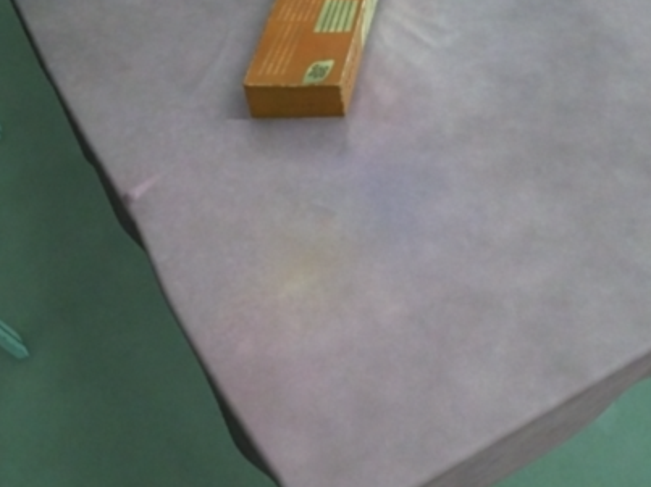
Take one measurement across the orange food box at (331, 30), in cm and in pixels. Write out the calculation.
True span ≈ 9.7 cm
Opposite edges: (270, 14), (365, 40)
Apparent span = √((365 − 270)² + (40 − 14)²) = 98 px
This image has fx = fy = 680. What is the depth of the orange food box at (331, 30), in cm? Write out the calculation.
Depth = focal length × true span ÷ apparent span = 680 × 9.7 ÷ 98 = 67.3 cm
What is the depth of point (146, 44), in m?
0.700
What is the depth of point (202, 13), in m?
0.722
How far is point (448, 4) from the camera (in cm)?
72.4
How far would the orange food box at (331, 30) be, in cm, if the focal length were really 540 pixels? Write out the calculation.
Depth = focal length × true span ÷ apparent span = 540 × 9.7 ÷ 98 = 53.4 cm
